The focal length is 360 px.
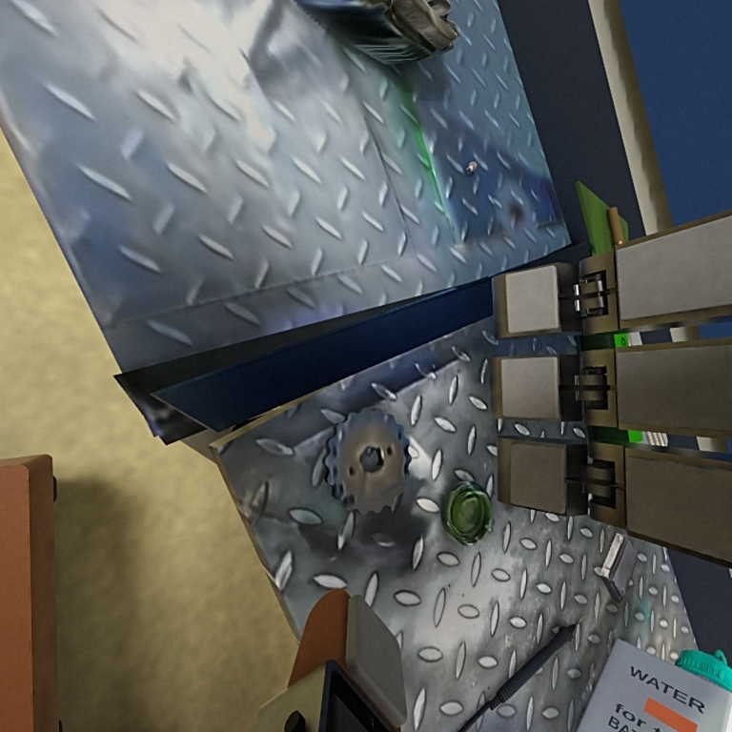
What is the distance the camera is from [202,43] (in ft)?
0.776

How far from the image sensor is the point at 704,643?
22.97 inches

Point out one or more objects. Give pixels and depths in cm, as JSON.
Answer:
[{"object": "black multimeter probe", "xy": [512, 684], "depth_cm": 30.4}, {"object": "metal sprocket", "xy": [350, 476], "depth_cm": 25.0}, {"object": "green glass cup", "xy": [464, 523], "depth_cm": 30.2}]

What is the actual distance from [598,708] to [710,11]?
3.160 feet

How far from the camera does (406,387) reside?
292mm

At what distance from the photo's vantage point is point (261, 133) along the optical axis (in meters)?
0.251

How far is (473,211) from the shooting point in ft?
1.189

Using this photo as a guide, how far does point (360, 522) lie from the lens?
0.256m

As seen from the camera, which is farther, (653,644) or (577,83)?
(577,83)

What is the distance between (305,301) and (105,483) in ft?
2.581

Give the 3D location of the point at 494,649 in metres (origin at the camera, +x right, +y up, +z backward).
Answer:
(0.110, -0.242, -0.309)

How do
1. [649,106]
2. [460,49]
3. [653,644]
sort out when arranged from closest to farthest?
[460,49], [653,644], [649,106]

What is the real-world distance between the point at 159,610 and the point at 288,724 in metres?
0.966

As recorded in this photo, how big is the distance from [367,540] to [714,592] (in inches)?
29.80

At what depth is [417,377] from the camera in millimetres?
299

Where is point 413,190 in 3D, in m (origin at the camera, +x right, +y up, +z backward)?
(0.042, 0.157, -0.322)

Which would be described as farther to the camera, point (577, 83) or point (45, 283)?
point (45, 283)

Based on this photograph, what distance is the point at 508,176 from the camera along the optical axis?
0.402 m
